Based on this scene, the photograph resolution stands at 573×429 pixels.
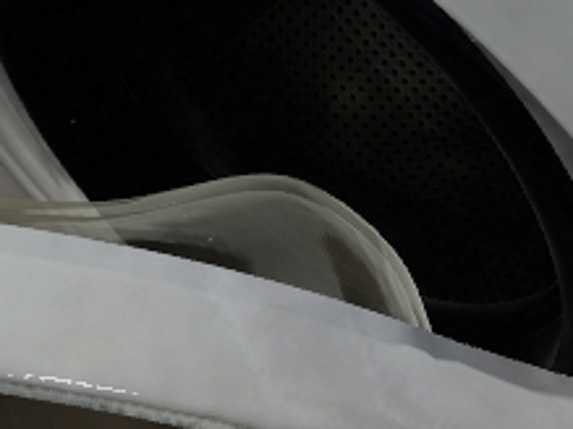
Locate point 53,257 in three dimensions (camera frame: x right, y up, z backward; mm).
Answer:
(-58, -11, -206)

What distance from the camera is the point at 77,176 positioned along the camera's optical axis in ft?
2.12

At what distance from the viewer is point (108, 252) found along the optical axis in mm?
209

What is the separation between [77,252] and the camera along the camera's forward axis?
0.682ft

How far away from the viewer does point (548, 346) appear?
0.47 meters

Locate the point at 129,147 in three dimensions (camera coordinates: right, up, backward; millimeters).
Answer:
(-121, 50, -654)

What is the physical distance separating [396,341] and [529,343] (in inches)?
12.58

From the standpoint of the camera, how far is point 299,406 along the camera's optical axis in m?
0.20

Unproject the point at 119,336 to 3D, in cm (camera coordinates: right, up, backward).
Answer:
(-4.1, -3.0, -19.9)

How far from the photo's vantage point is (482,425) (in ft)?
0.72

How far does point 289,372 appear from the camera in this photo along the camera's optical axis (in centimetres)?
20.6

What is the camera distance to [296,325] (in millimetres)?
212

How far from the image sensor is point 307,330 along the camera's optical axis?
213 mm
